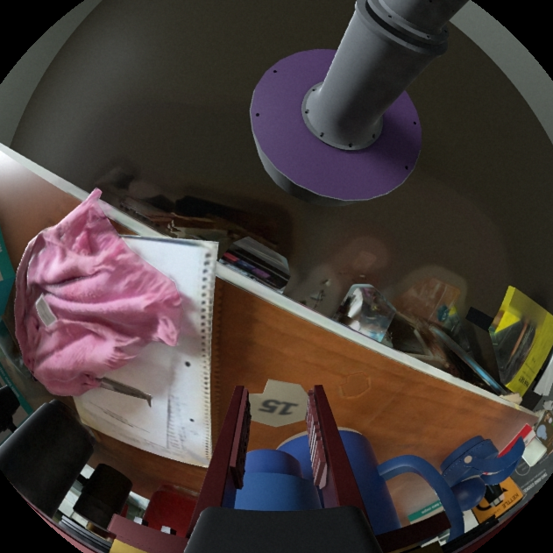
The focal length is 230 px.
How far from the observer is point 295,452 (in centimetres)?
18.6

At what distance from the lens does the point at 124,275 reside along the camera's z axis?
160 mm

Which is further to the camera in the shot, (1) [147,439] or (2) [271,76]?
(2) [271,76]

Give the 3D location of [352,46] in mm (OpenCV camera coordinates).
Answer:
(126, -385, 236)

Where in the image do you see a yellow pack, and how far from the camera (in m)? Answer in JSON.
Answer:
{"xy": [514, 328], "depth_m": 0.491}

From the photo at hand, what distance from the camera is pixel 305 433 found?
0.692 feet

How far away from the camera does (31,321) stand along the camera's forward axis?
179 millimetres

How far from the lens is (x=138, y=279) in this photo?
16.4cm

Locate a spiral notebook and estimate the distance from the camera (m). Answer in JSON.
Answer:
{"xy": [177, 400], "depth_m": 0.203}

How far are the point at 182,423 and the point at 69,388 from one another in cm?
14.8

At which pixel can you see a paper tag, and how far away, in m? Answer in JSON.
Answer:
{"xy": [286, 399], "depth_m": 0.098}

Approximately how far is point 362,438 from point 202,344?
0.20 m

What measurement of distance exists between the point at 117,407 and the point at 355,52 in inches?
24.92

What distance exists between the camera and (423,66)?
21.1 cm

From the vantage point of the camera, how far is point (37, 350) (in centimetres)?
17.3

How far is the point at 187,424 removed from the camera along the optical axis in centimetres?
21.1

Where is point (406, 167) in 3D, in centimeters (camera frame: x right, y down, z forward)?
(40.5, -34.0, 59.4)

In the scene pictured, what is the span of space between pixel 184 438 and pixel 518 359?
1.14m

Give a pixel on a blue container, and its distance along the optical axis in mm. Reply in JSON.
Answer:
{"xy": [454, 466], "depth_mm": 220}

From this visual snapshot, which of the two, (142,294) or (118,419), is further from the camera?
(118,419)

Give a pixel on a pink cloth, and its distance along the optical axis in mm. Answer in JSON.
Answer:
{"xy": [81, 298], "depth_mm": 156}

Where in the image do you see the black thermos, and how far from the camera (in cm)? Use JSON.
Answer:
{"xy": [74, 436], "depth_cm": 19.8}
